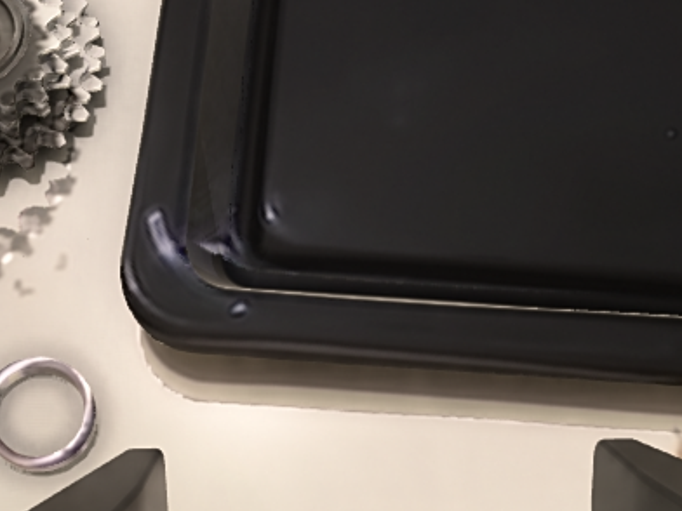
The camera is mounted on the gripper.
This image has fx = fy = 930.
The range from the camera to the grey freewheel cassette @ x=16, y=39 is 308 mm.
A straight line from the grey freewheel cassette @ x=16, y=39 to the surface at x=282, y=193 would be 105 mm long.
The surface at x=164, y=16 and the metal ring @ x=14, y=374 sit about 129 mm from each other.
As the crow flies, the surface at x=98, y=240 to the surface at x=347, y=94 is 103 mm.
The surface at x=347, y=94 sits 336 mm from the camera.
